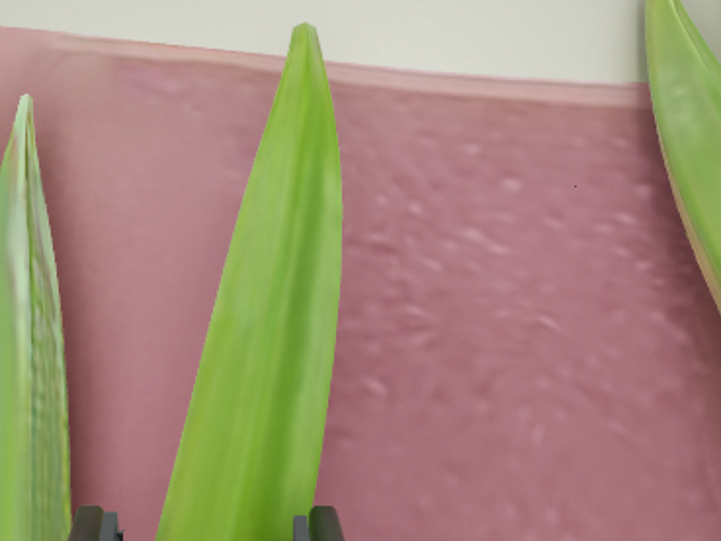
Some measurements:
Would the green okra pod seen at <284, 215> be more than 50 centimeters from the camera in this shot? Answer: No
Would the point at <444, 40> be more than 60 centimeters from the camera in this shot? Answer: No
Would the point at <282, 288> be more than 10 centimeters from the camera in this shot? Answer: Yes
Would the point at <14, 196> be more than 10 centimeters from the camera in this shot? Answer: Yes
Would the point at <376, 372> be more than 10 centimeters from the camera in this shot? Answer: Yes
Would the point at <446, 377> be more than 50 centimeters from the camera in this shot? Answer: No
